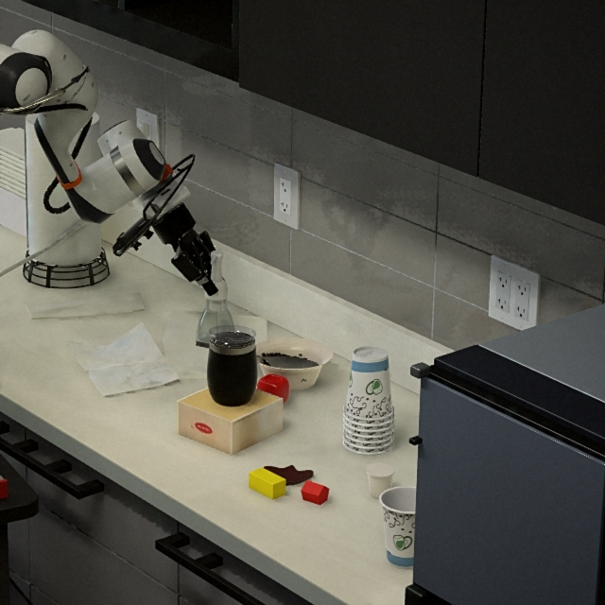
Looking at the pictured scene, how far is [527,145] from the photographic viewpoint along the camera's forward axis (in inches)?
130.02

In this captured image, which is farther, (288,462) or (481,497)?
(288,462)

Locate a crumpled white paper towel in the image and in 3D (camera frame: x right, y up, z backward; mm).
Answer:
(147, 365), at (-282, -115, -4226)

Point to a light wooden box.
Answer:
[203,425]

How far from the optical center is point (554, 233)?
3.81 meters

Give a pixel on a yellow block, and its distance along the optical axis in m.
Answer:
(266, 481), 3.750 m

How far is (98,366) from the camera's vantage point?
4233mm

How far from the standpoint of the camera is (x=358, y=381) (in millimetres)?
3878

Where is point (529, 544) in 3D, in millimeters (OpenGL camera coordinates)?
(302, -322, -3068)

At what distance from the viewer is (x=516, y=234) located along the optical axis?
152.77 inches

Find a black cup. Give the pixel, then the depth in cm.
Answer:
[234, 388], 390.7 cm

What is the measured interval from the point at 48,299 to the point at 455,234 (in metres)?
0.94

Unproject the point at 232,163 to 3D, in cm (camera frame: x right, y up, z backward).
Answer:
(-13.6, 26.9, -446.9)

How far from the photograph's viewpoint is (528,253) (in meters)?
3.87

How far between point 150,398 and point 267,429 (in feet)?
0.87

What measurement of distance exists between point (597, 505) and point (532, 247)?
0.97 m

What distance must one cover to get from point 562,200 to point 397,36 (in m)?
0.40

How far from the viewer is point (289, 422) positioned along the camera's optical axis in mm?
4031

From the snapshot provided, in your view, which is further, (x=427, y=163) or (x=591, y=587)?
(x=427, y=163)

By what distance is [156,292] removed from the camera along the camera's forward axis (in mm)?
4586

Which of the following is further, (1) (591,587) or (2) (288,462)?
(2) (288,462)

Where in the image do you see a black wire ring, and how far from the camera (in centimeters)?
(49, 270), 458.8 centimeters
